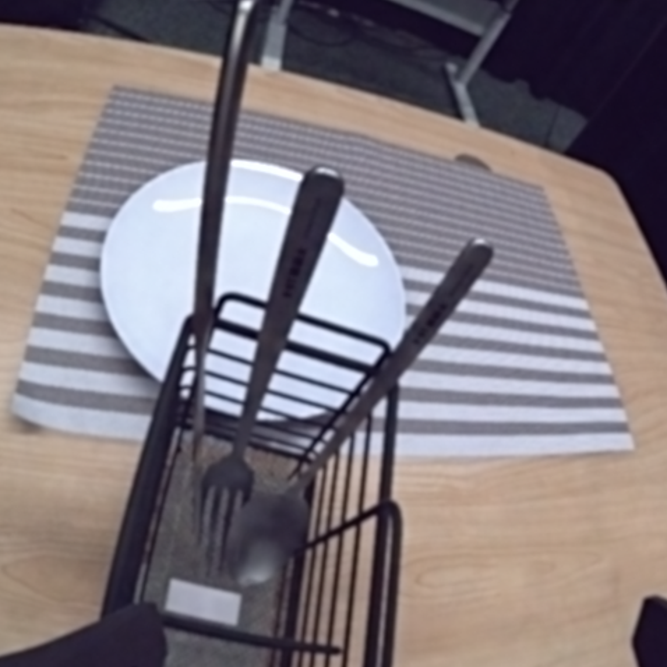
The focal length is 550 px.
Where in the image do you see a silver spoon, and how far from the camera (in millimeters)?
(270, 514), 244 millimeters

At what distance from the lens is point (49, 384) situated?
0.277 metres

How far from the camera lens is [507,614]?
296 millimetres

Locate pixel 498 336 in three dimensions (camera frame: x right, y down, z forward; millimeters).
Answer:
(128, 3, 410)

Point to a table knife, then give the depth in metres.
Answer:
[229,66], 0.138 metres

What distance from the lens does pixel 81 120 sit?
383 millimetres

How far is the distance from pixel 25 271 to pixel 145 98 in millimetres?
196

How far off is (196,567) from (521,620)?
20.4cm

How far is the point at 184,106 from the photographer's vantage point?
42.6cm

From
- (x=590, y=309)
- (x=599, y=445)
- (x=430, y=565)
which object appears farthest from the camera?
(x=590, y=309)

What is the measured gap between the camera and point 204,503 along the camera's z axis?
0.769 ft

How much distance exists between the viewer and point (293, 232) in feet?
0.508

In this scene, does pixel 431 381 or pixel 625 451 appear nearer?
pixel 431 381

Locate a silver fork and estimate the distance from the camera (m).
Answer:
[293, 268], 0.162 m

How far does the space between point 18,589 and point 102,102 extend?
366mm

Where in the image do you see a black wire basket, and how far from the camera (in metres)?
(230, 632), 0.152 metres

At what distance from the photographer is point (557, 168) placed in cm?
59.5

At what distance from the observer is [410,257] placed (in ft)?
1.385

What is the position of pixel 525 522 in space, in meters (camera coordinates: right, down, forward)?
(0.126, 0.128, 0.335)

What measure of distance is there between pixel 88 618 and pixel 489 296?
364 millimetres

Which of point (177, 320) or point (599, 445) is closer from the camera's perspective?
point (177, 320)
